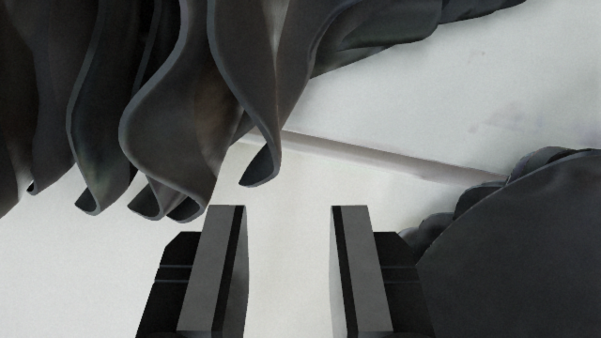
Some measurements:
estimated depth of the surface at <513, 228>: 25.1 centimetres
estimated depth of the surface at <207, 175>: 19.0 centimetres
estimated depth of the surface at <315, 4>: 21.2 centimetres
